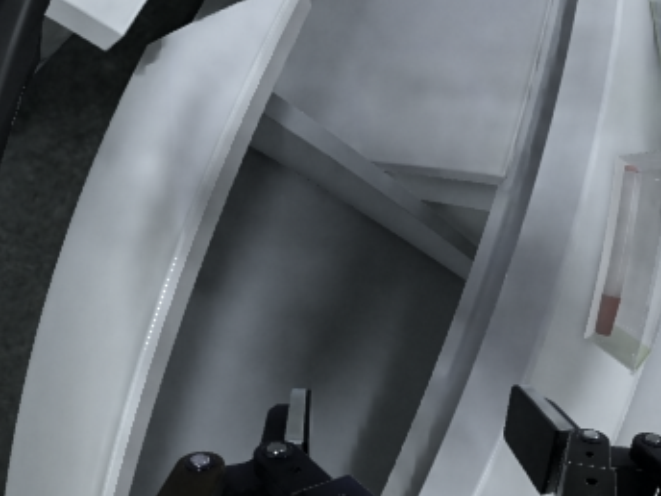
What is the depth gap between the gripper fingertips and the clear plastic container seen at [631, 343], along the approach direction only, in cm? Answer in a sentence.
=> Projected onto the approach axis, the distance from the fingertips to the clear plastic container seen at [631, 343] comes to 12 cm.
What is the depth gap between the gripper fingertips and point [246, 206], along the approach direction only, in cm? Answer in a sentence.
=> Projected onto the approach axis, the distance from the fingertips to point [246, 206] comes to 18 cm.
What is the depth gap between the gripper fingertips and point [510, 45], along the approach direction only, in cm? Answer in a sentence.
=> Projected onto the approach axis, the distance from the fingertips to point [510, 45] comes to 21 cm.
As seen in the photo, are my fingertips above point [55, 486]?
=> Yes.
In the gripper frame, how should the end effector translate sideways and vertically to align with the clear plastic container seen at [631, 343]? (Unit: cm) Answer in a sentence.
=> The sideways and vertical offset from the gripper's axis to the clear plastic container seen at [631, 343] is 19 cm right and 2 cm down.
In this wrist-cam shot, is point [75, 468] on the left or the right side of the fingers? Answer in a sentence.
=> Point [75, 468] is positioned to the gripper's left.
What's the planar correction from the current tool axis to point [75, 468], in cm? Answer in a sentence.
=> Aligning the claw with point [75, 468] in gripper coordinates takes 14 cm left and 4 cm down.
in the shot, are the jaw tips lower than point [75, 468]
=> No.
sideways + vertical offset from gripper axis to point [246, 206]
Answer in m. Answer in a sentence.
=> The in-plane displacement from the gripper axis to point [246, 206] amounts to 0.08 m left and 0.06 m up.
